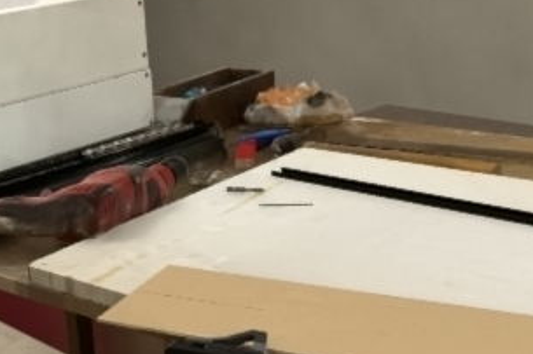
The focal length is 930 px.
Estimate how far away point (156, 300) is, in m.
0.883
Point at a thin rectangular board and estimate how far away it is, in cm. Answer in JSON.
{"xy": [214, 304], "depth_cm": 86.9}
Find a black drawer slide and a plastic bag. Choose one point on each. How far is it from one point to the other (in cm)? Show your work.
Black drawer slide: at (432, 199), depth ≈ 112.6 cm
Plastic bag: at (296, 105), depth ≈ 155.9 cm
Difference across the image ≈ 21.7 cm
Depth difference = 155.9 - 112.6 = 43.3 cm
Total distance = √(difference across the image² + depth difference²) = √(21.7² + 43.3²) = 48.4 cm
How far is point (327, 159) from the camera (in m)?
1.318
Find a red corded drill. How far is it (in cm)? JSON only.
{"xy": [102, 211], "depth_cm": 106.2}
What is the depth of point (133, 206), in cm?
112.8
